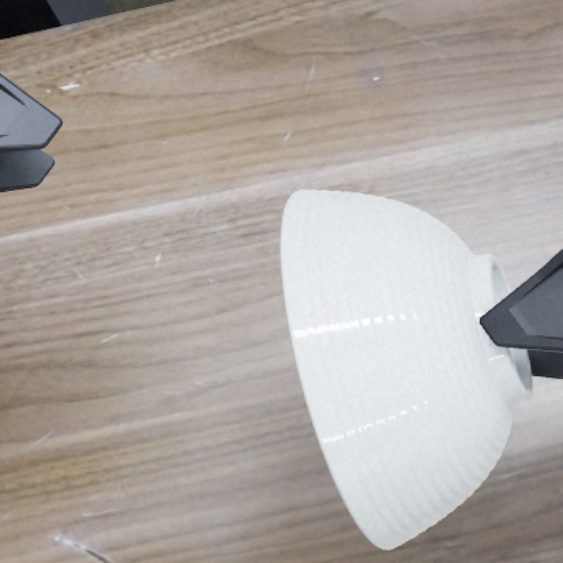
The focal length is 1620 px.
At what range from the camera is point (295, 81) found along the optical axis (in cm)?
82.0

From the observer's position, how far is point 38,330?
0.802 m

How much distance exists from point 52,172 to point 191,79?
8.6 centimetres

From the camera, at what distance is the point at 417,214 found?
604 mm

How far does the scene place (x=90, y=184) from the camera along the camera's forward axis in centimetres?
81.8

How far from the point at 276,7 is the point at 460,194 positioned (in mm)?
138

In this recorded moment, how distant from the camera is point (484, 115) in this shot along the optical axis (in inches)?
31.69

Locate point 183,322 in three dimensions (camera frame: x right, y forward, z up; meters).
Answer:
(-0.048, 0.795, -0.020)

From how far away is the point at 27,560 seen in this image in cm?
77.4

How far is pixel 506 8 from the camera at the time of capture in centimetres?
81.7

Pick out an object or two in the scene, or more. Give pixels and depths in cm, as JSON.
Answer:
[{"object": "white bowl", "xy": [396, 295], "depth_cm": 56.7}]

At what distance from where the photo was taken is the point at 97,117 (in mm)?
827

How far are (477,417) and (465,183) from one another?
240mm

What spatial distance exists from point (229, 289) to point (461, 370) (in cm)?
24.4

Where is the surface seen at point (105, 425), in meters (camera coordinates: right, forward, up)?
(-0.086, 0.787, -0.070)
